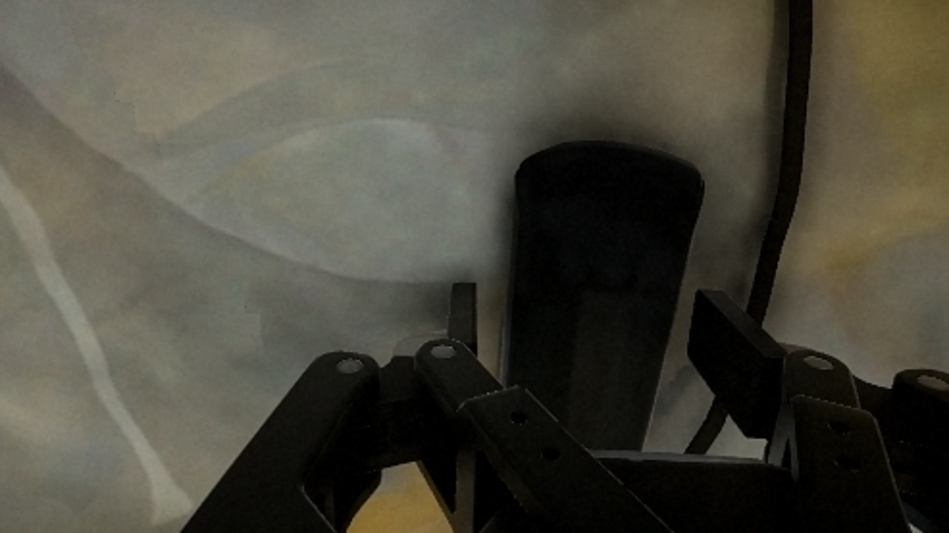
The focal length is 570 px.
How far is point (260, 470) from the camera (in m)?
0.082
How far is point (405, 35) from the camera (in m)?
0.130
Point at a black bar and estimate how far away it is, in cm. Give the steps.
Position in the image: (582, 268)
Opposite edges: (510, 272), (677, 311)
Size in the image = sqrt((677 - 510)^2 + (311 - 272)^2) = 171 px
Actual size: about 4.6 cm
Distance from the camera = focal length * actual size / size in the image = 570 * 4.6 / 171 = 15.3 cm
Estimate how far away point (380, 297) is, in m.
0.149
